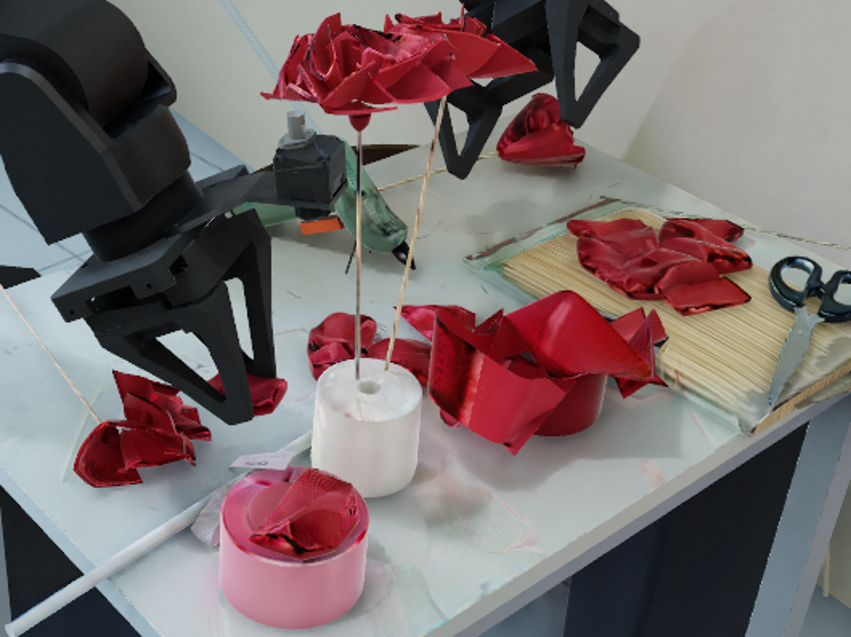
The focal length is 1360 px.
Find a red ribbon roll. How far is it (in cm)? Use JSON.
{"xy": [562, 342], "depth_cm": 76.0}
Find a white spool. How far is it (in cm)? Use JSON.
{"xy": [379, 438], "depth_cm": 73.4}
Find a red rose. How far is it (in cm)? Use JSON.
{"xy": [180, 422], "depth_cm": 76.8}
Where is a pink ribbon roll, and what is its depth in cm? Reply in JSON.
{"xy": [321, 586], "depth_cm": 65.6}
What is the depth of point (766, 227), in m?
1.652
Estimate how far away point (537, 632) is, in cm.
163.8
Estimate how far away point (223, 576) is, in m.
0.678
